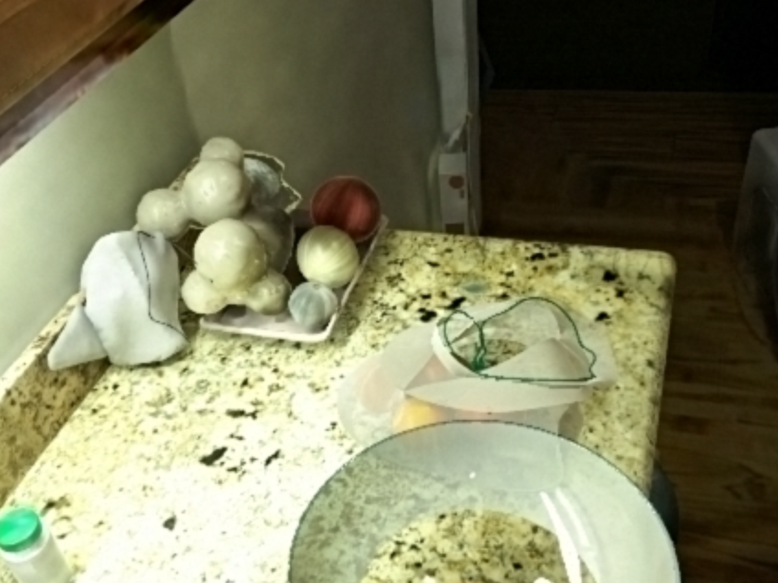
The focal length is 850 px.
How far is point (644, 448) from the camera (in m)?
0.840
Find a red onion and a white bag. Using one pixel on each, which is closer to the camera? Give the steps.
Red onion: pixel (356, 213), depth: about 110.8 cm
White bag: pixel (512, 385), depth: about 82.9 cm
Depths: 82.9 < 110.8
Closer to the camera: white bag
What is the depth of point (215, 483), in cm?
89.3
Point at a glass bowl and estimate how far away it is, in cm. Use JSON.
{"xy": [494, 508], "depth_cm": 76.9}
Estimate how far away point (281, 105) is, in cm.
147.1
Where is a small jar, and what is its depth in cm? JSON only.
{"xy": [41, 558], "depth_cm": 78.0}
